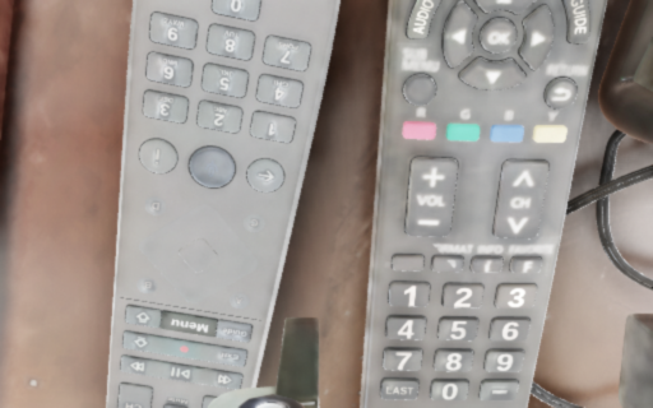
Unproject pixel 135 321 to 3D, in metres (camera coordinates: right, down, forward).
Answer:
(-0.054, 0.033, 0.209)

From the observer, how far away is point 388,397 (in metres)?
0.213

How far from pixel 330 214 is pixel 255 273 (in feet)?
0.101

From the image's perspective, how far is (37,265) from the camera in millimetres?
226

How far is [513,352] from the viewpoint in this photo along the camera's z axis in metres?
0.208

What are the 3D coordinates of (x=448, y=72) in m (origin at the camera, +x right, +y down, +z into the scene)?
(0.029, -0.031, 0.174)

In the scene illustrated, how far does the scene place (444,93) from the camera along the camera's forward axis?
0.578 ft

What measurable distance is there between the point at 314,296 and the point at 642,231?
0.330 feet

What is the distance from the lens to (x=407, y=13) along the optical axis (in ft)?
0.552

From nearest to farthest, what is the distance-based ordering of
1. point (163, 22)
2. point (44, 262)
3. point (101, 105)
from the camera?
point (163, 22) → point (101, 105) → point (44, 262)

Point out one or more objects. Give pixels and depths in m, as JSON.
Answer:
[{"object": "black cable", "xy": [630, 180], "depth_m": 0.203}]

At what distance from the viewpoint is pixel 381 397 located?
21.3 centimetres

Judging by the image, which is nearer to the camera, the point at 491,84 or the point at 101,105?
the point at 491,84

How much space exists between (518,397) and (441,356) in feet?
0.097

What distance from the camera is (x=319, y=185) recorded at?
21.4 cm

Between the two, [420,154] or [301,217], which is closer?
[420,154]

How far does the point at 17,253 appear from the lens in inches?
8.80

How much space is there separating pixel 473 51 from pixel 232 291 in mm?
91
